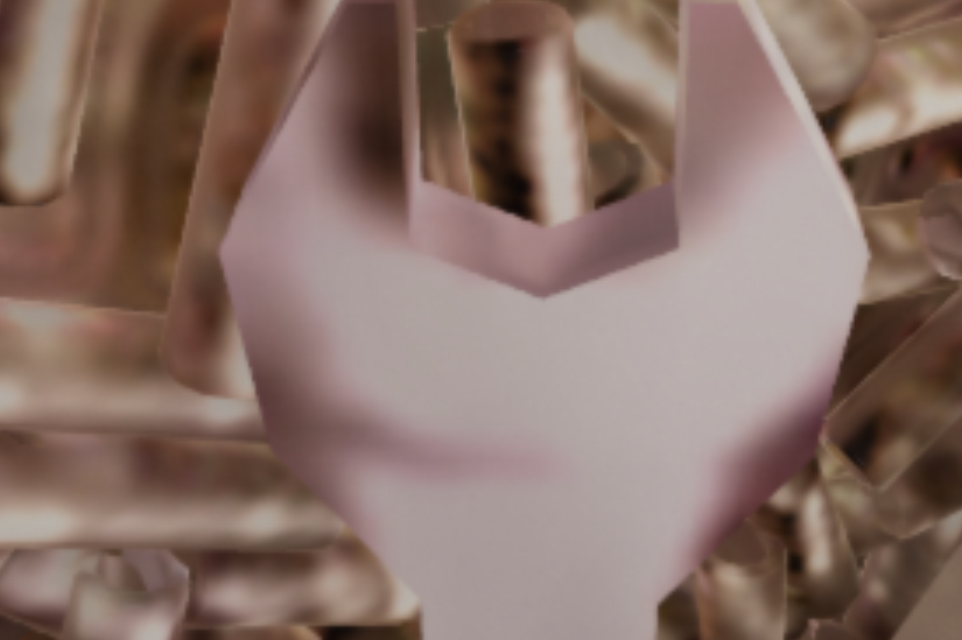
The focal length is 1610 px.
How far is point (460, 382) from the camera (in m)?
0.068
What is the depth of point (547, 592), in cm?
7.3
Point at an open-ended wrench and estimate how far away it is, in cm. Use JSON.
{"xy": [435, 365], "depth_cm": 6.7}
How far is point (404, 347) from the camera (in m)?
0.067
